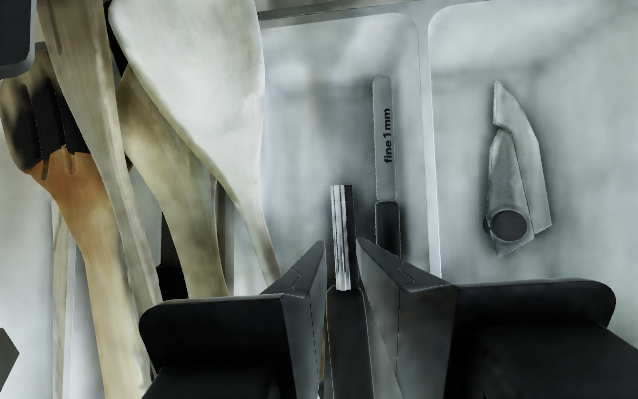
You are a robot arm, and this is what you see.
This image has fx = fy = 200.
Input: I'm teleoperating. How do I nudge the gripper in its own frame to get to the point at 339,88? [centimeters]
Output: right: 0.2 cm, up: 9.2 cm and forward: 5.7 cm
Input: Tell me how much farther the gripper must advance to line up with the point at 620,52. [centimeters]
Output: approx. 1.0 cm
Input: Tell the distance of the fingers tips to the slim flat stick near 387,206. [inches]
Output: approx. 1.4 in
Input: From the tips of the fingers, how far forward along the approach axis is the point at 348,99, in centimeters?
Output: approx. 5.6 cm
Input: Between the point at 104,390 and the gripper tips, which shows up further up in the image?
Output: the gripper tips
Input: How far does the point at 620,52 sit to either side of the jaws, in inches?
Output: right: 5.0 in
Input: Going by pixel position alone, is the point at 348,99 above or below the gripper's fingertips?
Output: above
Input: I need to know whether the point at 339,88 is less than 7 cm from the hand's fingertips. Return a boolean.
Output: false
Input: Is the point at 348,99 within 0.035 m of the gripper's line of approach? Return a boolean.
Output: false
